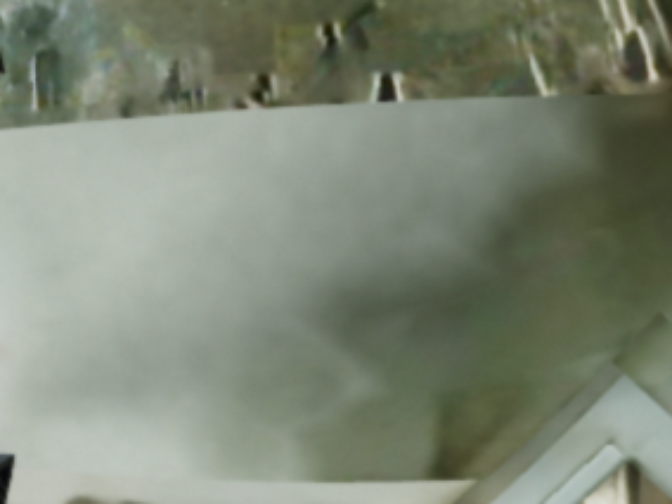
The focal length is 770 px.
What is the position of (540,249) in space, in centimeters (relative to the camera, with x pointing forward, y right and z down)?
(14.6, 4.0, 0.0)

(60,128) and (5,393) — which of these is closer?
(60,128)

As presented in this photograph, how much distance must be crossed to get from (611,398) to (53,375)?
0.12 meters

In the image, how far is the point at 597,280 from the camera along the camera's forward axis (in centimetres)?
14.7

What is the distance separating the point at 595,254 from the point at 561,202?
13mm

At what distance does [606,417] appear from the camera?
0.16 meters

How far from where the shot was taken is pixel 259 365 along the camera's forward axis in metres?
0.16

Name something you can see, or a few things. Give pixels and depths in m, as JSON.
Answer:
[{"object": "grey metal sheet", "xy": [39, 292], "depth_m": 0.157}]

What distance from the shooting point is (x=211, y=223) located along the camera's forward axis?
149mm

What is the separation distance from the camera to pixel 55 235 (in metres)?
0.15

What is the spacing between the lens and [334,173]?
14.5cm

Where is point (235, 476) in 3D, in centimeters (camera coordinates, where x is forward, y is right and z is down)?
(16.6, -2.2, 5.1)

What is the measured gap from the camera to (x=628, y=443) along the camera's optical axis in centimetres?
15.9

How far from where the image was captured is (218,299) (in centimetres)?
15.4

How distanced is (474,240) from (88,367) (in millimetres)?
87

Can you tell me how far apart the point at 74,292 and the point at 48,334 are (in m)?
0.01
